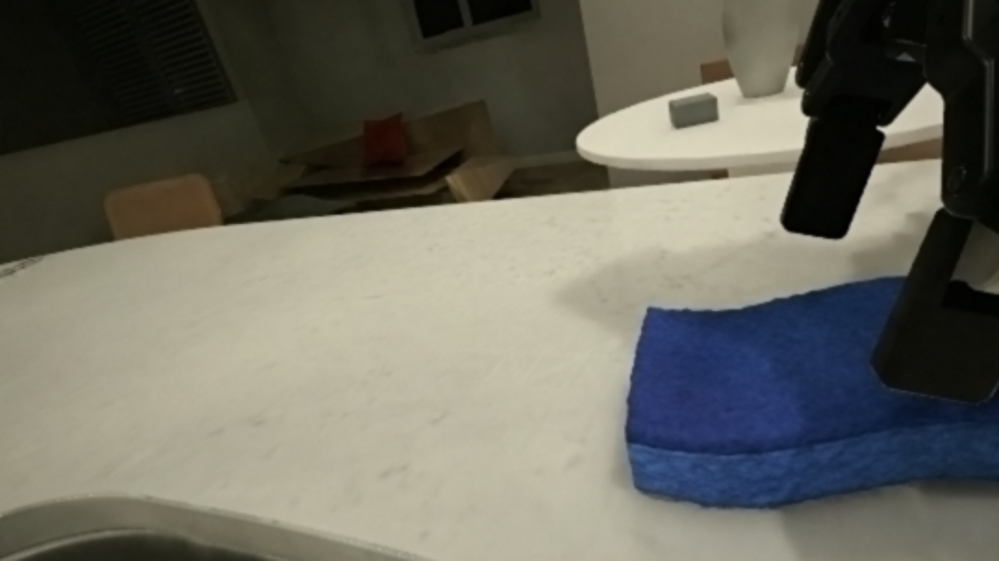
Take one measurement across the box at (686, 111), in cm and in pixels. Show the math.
Actual size: about 11.9 cm
Edges: (669, 115), (716, 106)
Size in the image = sqrt((716 - 669)^2 + (115 - 106)^2) = 48 px
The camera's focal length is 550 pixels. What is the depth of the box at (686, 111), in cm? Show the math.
Distance = focal length * actual size / size in the image = 550 * 11.9 / 48 = 136.4 cm
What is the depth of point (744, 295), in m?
0.246
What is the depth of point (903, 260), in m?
0.244
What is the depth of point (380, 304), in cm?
32.9
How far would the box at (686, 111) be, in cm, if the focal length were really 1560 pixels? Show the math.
Distance = focal length * actual size / size in the image = 1560 * 11.9 / 48 = 386.8 cm
